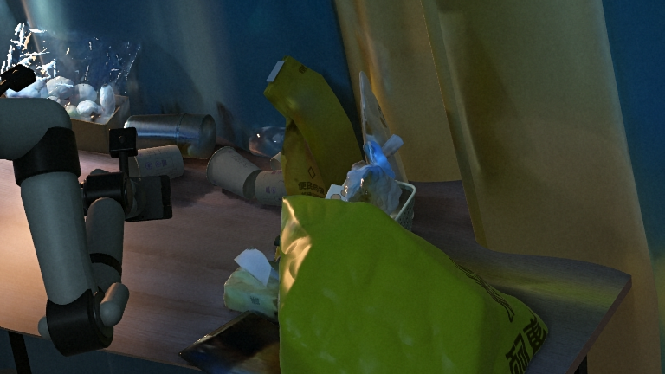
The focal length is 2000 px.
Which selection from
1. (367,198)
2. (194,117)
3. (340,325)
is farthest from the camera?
(194,117)

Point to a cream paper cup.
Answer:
(222,171)

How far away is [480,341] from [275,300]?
15.09 inches

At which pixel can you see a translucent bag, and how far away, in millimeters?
(378, 132), 3153 millimeters

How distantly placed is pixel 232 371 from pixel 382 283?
29.0cm

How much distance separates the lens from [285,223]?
293.7 centimetres

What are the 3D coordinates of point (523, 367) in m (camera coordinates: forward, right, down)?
(2.883, 0.275, 0.260)

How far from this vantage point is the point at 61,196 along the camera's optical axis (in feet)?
8.655

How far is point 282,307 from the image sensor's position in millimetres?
2812

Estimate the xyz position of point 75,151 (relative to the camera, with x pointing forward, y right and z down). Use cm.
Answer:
(267.5, -34.3, -4.8)

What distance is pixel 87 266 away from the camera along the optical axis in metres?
2.647

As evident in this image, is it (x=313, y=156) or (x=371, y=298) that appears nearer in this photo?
(x=371, y=298)

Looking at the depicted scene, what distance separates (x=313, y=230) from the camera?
112.95 inches

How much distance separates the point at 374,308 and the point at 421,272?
8.6 centimetres

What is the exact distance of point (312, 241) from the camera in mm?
2850

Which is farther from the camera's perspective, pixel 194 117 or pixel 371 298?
pixel 194 117

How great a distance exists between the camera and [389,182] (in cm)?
308.4

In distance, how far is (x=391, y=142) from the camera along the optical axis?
315.1 cm

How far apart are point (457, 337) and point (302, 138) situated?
0.549 meters
